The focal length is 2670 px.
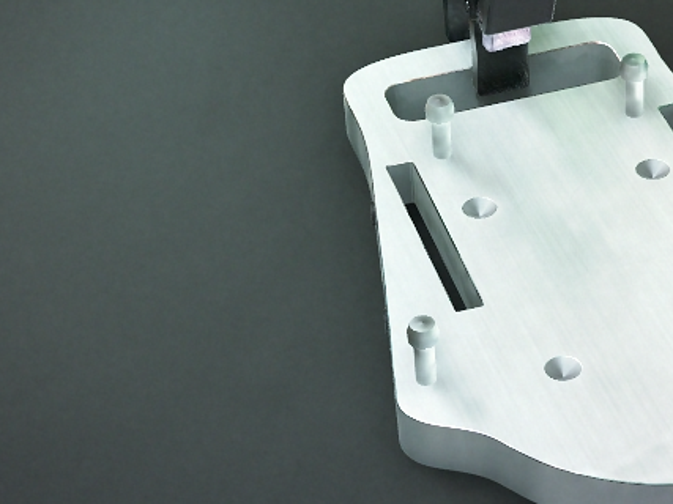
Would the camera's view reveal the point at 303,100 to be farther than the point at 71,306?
Yes

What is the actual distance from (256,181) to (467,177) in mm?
93

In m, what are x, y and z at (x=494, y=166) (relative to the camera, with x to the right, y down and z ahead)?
(0.061, -0.033, 1.029)

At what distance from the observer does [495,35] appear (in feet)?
3.43

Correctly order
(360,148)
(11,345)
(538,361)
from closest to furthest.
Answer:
(538,361) → (11,345) → (360,148)

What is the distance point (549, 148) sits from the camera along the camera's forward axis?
1036mm

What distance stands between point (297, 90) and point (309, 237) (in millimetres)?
101

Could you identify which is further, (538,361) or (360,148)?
(360,148)

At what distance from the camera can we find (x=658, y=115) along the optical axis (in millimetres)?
1048

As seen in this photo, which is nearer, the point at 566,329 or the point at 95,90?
the point at 566,329

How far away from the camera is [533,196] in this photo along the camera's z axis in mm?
1012

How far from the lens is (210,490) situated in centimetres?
92.7

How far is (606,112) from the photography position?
1.05 m

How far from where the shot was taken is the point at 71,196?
1.07 m

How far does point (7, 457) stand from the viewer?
948 mm

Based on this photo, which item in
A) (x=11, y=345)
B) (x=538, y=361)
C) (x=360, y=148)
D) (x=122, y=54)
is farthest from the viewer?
(x=122, y=54)

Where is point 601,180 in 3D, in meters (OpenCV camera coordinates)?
(0.101, -0.027, 1.017)

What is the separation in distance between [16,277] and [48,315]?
0.03 metres

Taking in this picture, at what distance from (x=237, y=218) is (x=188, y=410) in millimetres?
114

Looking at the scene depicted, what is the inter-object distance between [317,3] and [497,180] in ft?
0.60

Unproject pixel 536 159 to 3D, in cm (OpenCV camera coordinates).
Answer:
(7.7, -3.6, 103.1)

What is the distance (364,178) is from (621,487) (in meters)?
0.22

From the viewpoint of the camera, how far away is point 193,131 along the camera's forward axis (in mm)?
1099
